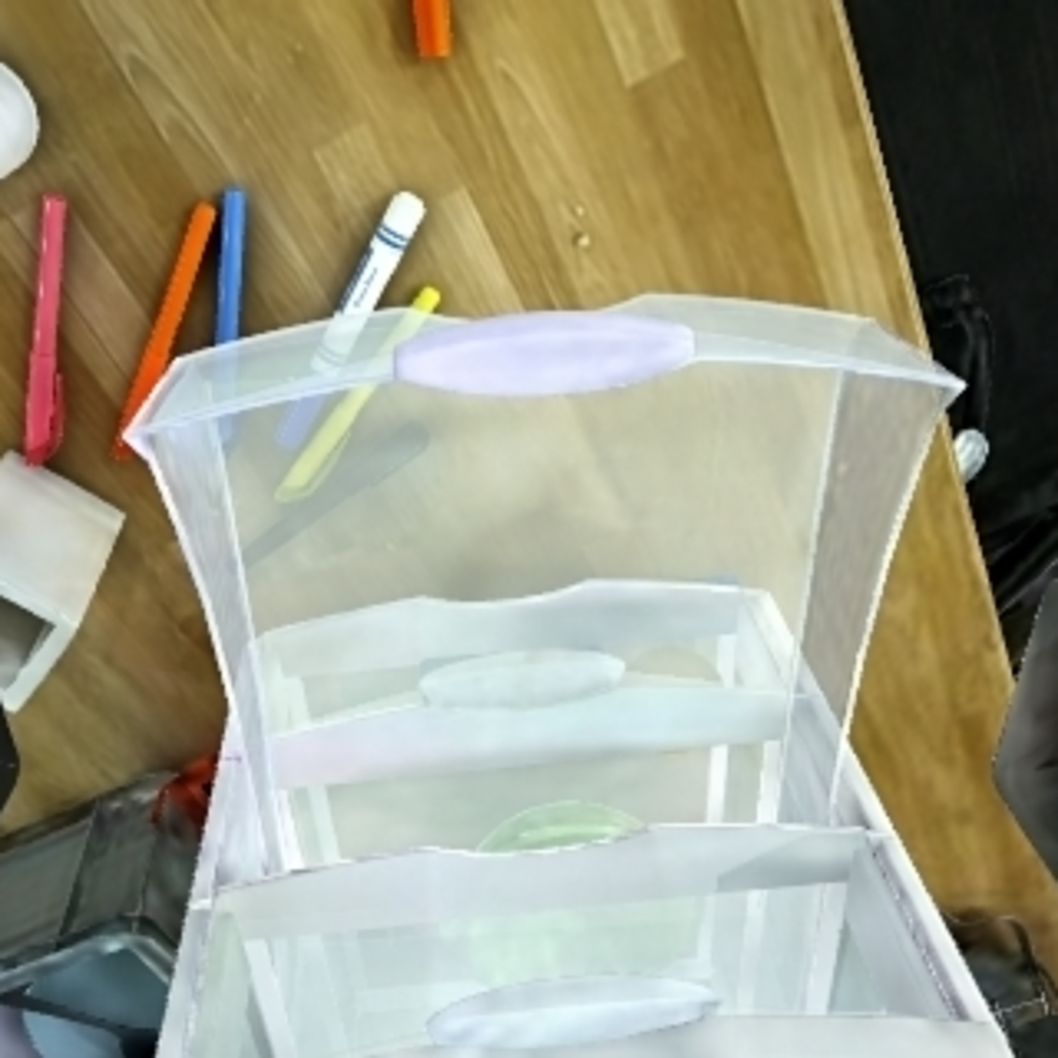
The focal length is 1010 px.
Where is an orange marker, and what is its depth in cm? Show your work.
Location: (186, 256)
Edges: (157, 353), (208, 205)
Size in the image = sqrt((208 - 157)^2 + (353 - 205)^2) = 157 px
Actual size ≈ 7.4 cm
Distance = focal length * actual size / size in the image = 1010 * 7.4 / 157 = 47.6 cm
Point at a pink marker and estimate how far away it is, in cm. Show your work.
Location: (47, 252)
Edges: (43, 353), (54, 195)
Size in the image = sqrt((54 - 43)^2 + (353 - 195)^2) = 158 px
Actual size ≈ 7.4 cm
Distance = focal length * actual size / size in the image = 1010 * 7.4 / 158 = 47.3 cm
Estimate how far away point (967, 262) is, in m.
1.273
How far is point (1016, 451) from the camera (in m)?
1.420
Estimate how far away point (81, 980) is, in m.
0.724
